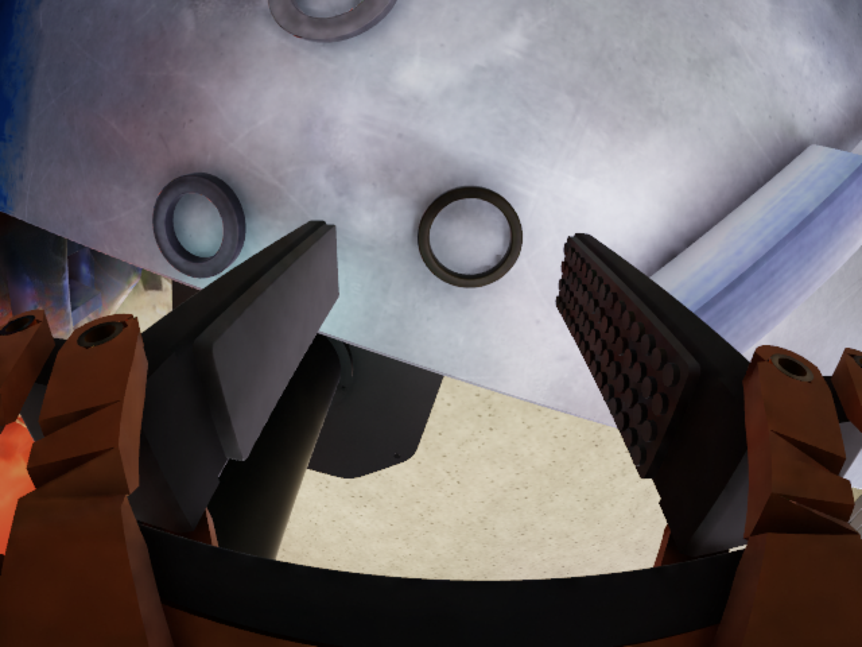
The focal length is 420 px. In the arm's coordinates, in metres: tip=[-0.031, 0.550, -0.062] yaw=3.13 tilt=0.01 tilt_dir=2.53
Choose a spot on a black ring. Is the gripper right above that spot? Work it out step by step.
Black ring: at (496, 271)
Where the gripper would land: (448, 228)
Error right in the image ≈ 0.018 m
Error up in the image ≈ -0.014 m
Image right, in the arm's axes = (cos(yaw), sin(yaw)) = (cos(3.13), sin(3.13)) = (-1.000, 0.012)
Image up, in the arm's axes = (-sin(yaw), cos(yaw)) = (-0.012, -1.000)
Move = error right × image right + error up × image up = 0.018 × (-1.000, 0.012) + (-0.014) × (-0.012, -1.000) = (-0.018, 0.014) m
Target = tip + move = (-0.031, 0.550) + (-0.018, 0.014) = (-0.049, 0.564) m
Length of the move = √((-0.018)² + 0.014²) = 0.023 m
Lined up (within 0.02 m)? 0.023 ≥ 0.02, so no
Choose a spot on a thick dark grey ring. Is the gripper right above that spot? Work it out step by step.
Thick dark grey ring: at (236, 241)
Where the gripper would land: (448, 228)
Error right in the image ≈ -0.076 m
Error up in the image ≈ -0.004 m
Image right, in the arm's axes = (cos(yaw), sin(yaw)) = (cos(3.13), sin(3.13)) = (-1.000, 0.012)
Image up, in the arm's axes = (-sin(yaw), cos(yaw)) = (-0.012, -1.000)
Move = error right × image right + error up × image up = -0.076 × (-1.000, 0.012) + (-0.004) × (-0.012, -1.000) = (0.076, 0.003) m
Target = tip + move = (-0.031, 0.550) + (0.076, 0.003) = (0.045, 0.553) m
Length of the move = √(0.076² + 0.003²) = 0.076 m
Lined up (within 0.02 m)? 0.076 ≥ 0.02, so no
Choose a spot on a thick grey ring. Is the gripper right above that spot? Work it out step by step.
Thick grey ring: at (368, 11)
Where the gripper would land: (448, 228)
Error right in the image ≈ -0.027 m
Error up in the image ≈ 0.074 m
Image right, in the arm's axes = (cos(yaw), sin(yaw)) = (cos(3.13), sin(3.13)) = (-1.000, 0.012)
Image up, in the arm's axes = (-sin(yaw), cos(yaw)) = (-0.012, -1.000)
Move = error right × image right + error up × image up = -0.027 × (-1.000, 0.012) + 0.074 × (-0.012, -1.000) = (0.026, -0.074) m
Target = tip + move = (-0.031, 0.550) + (0.026, -0.074) = (-0.005, 0.476) m
Length of the move = √(0.026² + (-0.074)²) = 0.078 m
Lined up (within 0.02 m)? 0.078 ≥ 0.02, so no
